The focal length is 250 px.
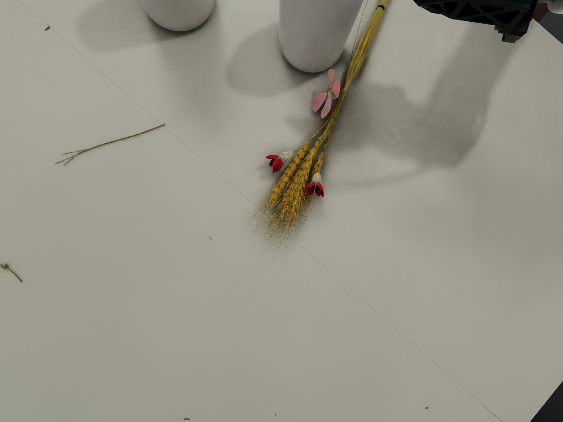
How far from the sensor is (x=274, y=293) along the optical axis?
0.978 ft

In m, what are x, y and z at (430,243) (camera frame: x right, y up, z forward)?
(0.178, -0.039, 0.306)

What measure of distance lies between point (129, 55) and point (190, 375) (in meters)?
0.382

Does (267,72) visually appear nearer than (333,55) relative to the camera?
No

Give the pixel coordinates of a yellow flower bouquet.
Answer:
(297,188)

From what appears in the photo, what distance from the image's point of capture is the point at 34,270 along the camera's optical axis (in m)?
0.289

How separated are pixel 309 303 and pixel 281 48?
11.85 inches

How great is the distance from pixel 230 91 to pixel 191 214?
154 millimetres

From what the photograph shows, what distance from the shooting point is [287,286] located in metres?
0.299

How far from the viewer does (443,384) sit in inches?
11.87

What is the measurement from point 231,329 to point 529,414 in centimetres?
36.6

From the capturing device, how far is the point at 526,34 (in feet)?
1.045

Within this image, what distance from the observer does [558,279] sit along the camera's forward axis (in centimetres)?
31.0

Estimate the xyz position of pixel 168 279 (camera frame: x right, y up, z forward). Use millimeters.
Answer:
(-132, -80, 294)

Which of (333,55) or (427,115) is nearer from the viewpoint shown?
(333,55)

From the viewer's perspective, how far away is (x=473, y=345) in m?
0.304

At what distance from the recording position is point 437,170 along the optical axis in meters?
0.309

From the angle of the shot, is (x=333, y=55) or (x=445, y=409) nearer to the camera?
(x=333, y=55)
